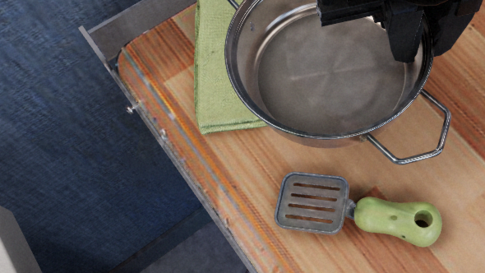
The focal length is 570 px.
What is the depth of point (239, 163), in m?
0.336
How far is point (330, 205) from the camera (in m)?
0.308
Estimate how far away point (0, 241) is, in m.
0.324
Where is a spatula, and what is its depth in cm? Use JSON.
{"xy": [379, 213], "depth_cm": 30.2}
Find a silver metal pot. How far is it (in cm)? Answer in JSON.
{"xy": [268, 47], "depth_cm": 31.0}
